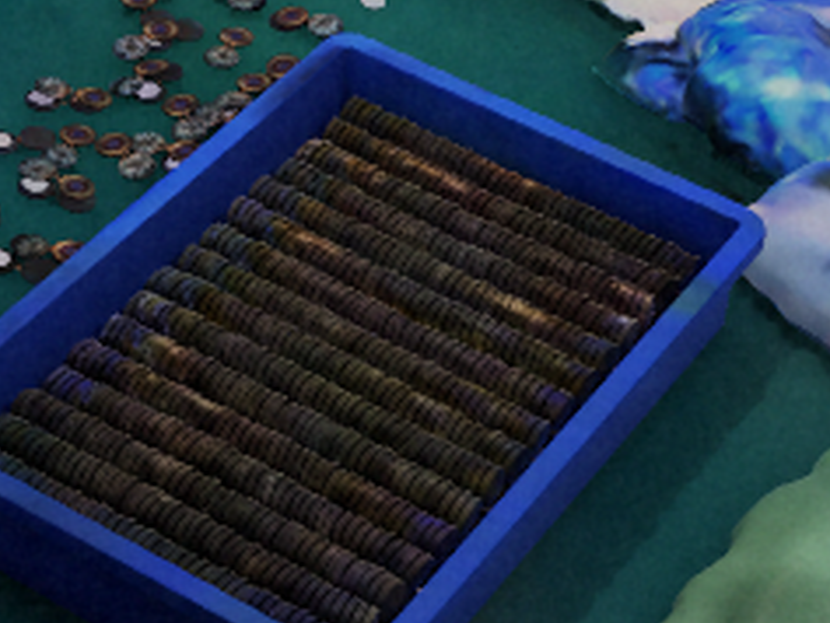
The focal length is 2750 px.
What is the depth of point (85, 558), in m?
1.43
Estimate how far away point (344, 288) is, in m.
1.63
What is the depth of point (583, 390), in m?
1.58
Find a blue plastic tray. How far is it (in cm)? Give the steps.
Location: (57, 320)
Endpoints: (140, 198), (538, 539)
Size in pixels = √((538 - 140)² + (539 - 198)²) = 524 px
Physical size ≈ 31.1 cm
Depth = focal length · physical size / size in pixels = 2750 · 31.1 / 524 = 163.2 cm
